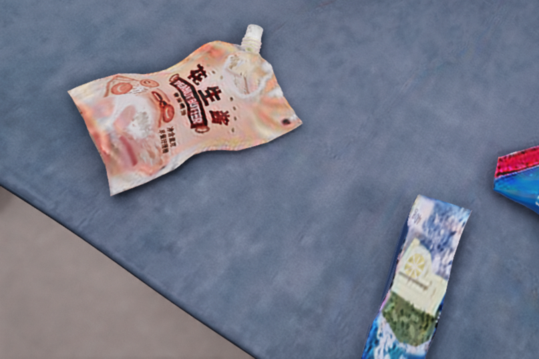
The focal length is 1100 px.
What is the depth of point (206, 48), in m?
1.039
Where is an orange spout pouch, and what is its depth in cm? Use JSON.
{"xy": [248, 110], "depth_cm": 102.5}
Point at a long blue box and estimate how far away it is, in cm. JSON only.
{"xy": [418, 303], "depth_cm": 94.6}
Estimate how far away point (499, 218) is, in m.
1.026
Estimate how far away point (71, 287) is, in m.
1.679
